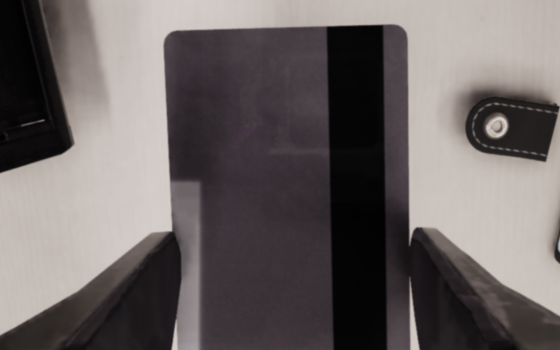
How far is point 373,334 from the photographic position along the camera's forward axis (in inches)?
6.02

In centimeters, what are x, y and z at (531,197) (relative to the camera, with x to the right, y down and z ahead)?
(10.0, 0.9, 26.0)

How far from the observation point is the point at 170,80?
0.149 meters

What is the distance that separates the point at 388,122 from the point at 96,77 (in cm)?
14.4

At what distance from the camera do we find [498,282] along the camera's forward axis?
0.108 m

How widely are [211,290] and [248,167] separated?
30 millimetres

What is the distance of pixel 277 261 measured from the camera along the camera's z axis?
0.152 m

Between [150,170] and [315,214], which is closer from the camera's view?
[315,214]

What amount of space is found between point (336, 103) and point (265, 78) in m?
0.017

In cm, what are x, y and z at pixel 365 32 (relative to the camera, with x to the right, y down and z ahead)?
(1.9, -3.1, 14.5)

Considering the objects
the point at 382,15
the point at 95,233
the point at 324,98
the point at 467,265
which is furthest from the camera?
the point at 95,233

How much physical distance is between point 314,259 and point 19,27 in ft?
0.427

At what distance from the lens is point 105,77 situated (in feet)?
0.833

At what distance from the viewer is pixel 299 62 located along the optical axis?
0.147m

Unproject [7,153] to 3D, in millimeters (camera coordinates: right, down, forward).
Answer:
(-86, -7, 213)

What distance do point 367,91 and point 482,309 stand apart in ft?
0.211

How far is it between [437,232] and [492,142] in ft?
0.378

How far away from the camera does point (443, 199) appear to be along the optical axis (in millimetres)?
262

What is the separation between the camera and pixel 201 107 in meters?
0.149

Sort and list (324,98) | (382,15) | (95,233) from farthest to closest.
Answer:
(95,233)
(382,15)
(324,98)

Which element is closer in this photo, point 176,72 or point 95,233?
point 176,72

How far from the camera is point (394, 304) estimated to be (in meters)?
0.152

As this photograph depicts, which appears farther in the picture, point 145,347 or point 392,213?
point 392,213
